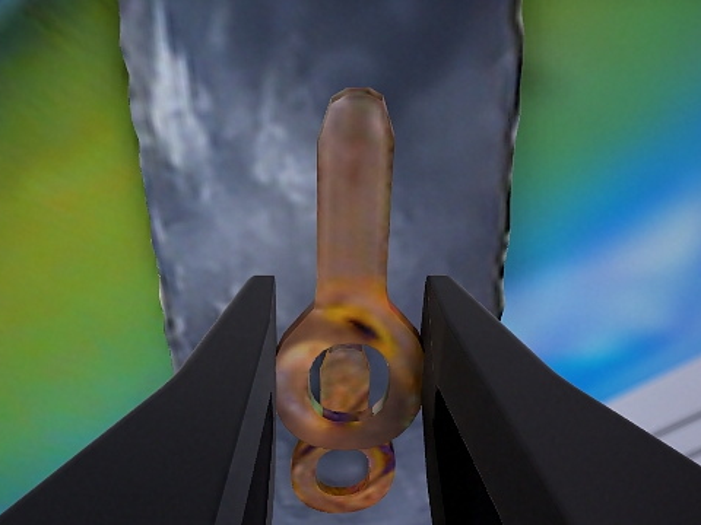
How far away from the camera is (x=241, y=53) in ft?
0.43

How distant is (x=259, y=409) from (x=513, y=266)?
81 mm

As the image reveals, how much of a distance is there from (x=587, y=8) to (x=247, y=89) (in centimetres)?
4.9

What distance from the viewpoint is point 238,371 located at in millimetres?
88

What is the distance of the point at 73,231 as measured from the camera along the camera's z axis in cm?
15.1

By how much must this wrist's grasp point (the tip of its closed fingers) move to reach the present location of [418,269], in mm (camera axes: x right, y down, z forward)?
(11, -6, 33)

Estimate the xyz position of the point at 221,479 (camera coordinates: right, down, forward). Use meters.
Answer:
(-0.009, 0.015, 0.068)

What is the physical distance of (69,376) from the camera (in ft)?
0.55

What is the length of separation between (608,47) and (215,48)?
2.22 inches

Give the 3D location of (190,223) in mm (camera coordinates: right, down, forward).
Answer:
(-25, -6, 149)

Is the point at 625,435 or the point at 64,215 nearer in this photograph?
the point at 625,435

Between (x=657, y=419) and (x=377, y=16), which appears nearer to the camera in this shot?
(x=377, y=16)

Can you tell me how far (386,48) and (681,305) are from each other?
0.247 ft

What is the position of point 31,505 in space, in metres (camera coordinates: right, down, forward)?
(-0.021, 0.016, 0.064)

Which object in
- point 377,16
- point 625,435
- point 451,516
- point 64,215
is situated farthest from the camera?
point 64,215

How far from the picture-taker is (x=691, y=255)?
0.17 meters

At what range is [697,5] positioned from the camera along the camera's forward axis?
138 mm

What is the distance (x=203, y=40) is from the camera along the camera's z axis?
0.13 m

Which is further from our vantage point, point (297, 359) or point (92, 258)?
point (92, 258)

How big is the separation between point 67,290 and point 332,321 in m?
0.06

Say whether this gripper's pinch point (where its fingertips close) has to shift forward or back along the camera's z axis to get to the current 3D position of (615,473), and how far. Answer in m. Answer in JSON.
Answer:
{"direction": "back", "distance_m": 0.053}

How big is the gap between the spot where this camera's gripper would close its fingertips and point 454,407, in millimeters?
27

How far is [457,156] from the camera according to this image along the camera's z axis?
143 millimetres

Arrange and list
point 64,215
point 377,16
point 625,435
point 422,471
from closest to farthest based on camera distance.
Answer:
point 625,435 → point 377,16 → point 64,215 → point 422,471

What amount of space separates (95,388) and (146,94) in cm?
6.2

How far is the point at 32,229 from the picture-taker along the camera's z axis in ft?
0.49

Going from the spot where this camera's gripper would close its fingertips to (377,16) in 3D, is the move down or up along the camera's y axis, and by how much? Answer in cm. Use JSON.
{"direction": "up", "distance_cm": 3.9}
